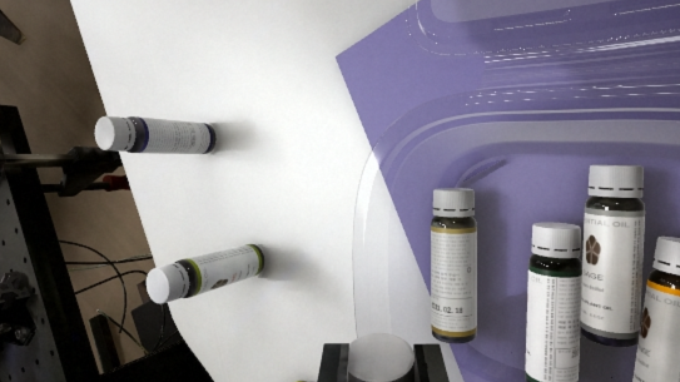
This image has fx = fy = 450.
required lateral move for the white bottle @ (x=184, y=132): left
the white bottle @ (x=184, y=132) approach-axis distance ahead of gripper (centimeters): 19.3
